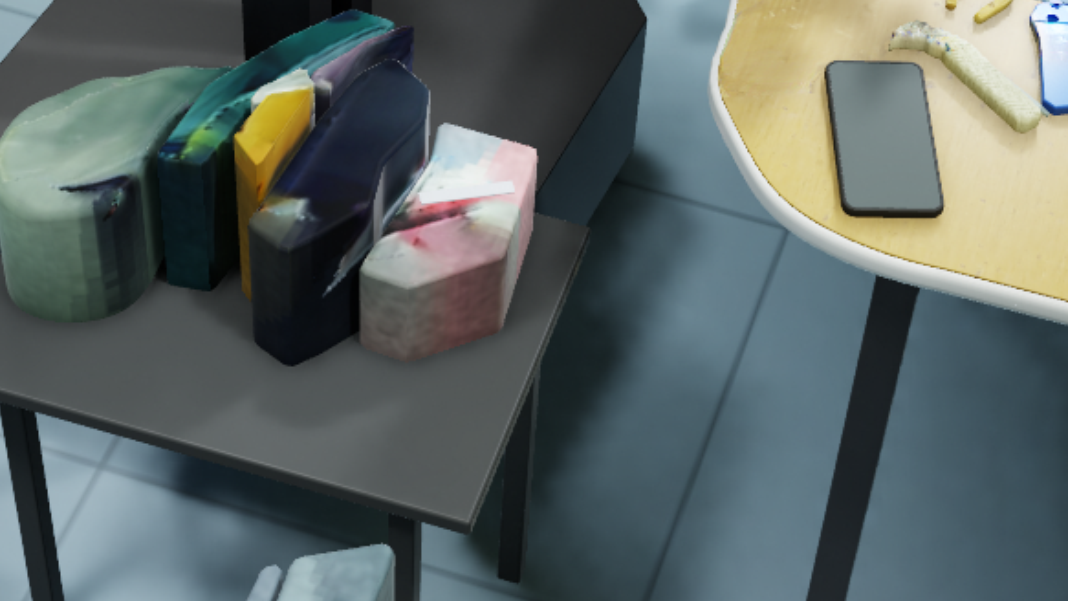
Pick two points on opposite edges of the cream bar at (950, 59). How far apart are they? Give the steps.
Actual span: about 13.6 cm
Endpoints: (899, 27), (1040, 117)
Span in the image = sqrt((1040 - 899)^2 + (117 - 27)^2) = 167 px
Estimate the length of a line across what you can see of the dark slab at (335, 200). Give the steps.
Actual span: about 28.7 cm
Endpoints: (271, 355), (394, 58)
Span in the image = sqrt((394 - 271)^2 + (355 - 58)^2) = 321 px
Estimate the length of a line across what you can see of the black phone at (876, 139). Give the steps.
Actual span: about 7.9 cm
Endpoints: (833, 145), (932, 133)
Span in the image = sqrt((932 - 833)^2 + (145 - 133)^2) = 100 px
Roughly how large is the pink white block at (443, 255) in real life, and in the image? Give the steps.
Actual span: about 21.6 cm
Endpoints: (411, 360), (482, 133)
Span in the image = sqrt((482 - 411)^2 + (360 - 133)^2) = 238 px
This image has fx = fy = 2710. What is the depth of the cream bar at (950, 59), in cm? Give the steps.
Distance = focal length * actual span / span in the image = 2710 * 13.6 / 167 = 220.7 cm
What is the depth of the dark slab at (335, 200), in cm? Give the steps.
Distance = focal length * actual span / span in the image = 2710 * 28.7 / 321 = 242.3 cm
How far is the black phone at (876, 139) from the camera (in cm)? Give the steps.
Distance = focal length * actual span / span in the image = 2710 * 7.9 / 100 = 214.1 cm
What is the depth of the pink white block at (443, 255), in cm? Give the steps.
Distance = focal length * actual span / span in the image = 2710 * 21.6 / 238 = 245.9 cm
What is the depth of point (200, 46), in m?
2.988
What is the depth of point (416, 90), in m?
2.399
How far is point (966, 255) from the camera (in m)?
2.006
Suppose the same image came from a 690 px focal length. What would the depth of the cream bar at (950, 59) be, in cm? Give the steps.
Distance = focal length * actual span / span in the image = 690 * 13.6 / 167 = 56.2 cm
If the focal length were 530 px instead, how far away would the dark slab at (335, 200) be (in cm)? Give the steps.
Distance = focal length * actual span / span in the image = 530 * 28.7 / 321 = 47.4 cm
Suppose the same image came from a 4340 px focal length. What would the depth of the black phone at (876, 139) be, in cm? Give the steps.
Distance = focal length * actual span / span in the image = 4340 * 7.9 / 100 = 342.9 cm
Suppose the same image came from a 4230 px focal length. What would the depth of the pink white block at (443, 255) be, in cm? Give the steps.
Distance = focal length * actual span / span in the image = 4230 * 21.6 / 238 = 383.9 cm
